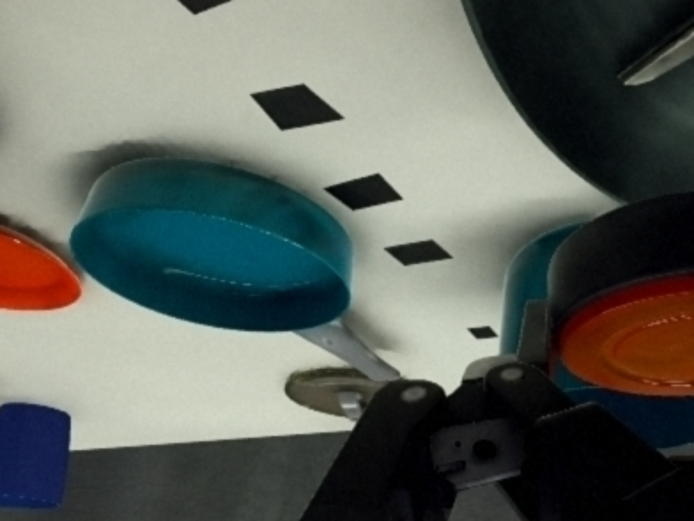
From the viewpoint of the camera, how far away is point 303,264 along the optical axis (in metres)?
0.34

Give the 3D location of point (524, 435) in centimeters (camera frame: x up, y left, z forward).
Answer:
(-3.0, -3.1, 10.2)

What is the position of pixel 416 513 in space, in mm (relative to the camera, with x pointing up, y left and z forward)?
(-42, -12, 101)

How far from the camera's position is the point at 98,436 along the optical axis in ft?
2.42

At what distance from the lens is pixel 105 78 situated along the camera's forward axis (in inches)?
10.16

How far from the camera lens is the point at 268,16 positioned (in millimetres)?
216

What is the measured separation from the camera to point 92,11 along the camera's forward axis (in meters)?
0.23

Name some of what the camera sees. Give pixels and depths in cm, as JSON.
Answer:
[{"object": "shallow teal pan", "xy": [123, 238], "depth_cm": 34.7}]

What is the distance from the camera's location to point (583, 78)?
0.599 ft

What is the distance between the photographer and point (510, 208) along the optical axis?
0.887ft

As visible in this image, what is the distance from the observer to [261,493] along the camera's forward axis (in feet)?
3.70
